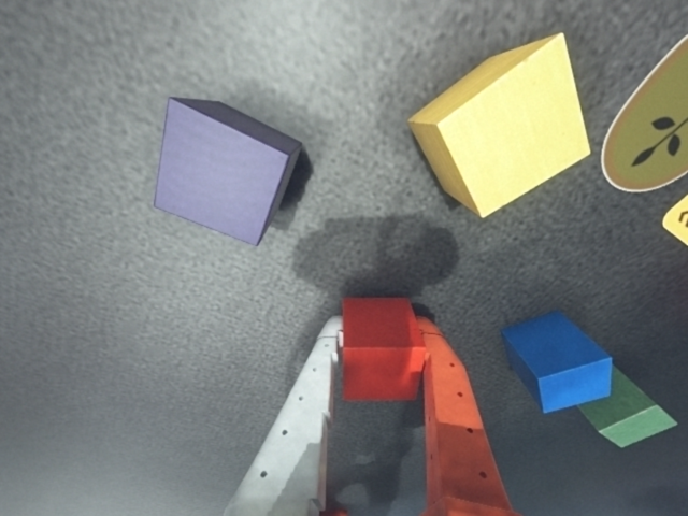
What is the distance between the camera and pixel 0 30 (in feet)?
0.240

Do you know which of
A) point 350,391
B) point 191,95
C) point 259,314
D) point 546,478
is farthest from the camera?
point 546,478

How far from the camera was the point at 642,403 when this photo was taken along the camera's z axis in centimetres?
12.8

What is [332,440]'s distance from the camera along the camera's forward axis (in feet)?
0.611

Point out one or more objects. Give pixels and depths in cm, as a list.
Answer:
- red cube (386, 357): 9.4 cm
- blue cube (560, 362): 11.3 cm
- purple cube (237, 157): 6.4 cm
- yellow cube (533, 104): 6.1 cm
- green cube (641, 414): 12.8 cm

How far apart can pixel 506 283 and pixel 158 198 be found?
0.458 ft

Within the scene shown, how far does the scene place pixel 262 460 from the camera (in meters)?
0.068

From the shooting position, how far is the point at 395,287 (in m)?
0.122

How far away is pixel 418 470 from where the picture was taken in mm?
214

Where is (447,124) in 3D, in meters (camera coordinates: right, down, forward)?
(0.025, -0.032, 0.062)

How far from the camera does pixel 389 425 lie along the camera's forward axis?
0.588 ft

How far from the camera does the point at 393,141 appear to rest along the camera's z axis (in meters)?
0.091

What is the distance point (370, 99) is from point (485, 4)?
3.9 centimetres

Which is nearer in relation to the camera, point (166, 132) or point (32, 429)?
point (166, 132)

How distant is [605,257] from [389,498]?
26.4 centimetres

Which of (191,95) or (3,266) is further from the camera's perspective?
(3,266)

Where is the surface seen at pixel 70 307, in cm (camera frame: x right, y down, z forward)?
(-12.8, 2.3, 12.1)

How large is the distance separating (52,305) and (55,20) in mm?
114
